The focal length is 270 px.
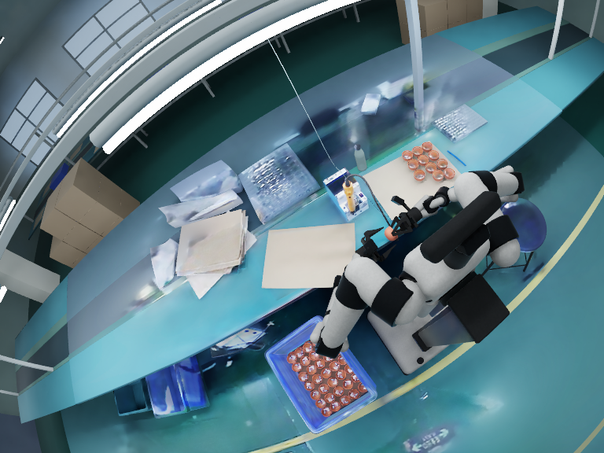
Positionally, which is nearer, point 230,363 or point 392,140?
point 392,140

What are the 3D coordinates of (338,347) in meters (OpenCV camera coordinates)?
(0.101, 0.334, 0.684)

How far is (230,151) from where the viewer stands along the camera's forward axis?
1.757m

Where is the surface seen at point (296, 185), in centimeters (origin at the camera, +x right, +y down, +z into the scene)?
(-2.6, -21.2, 135.9)

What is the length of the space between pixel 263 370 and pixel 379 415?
88.1 centimetres

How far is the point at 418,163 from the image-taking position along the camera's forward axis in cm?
121.6

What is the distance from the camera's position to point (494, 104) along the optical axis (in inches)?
48.91

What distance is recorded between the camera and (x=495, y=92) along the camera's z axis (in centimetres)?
127.5

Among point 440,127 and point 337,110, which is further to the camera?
point 337,110

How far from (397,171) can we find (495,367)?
1424 mm

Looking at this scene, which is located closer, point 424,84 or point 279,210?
point 279,210

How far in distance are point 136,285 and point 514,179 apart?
203.5 centimetres

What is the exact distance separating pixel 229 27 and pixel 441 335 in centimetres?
104.5

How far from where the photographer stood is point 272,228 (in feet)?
4.440

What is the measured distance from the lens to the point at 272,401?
5.328 ft

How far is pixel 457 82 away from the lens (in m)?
1.415

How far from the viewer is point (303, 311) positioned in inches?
73.60
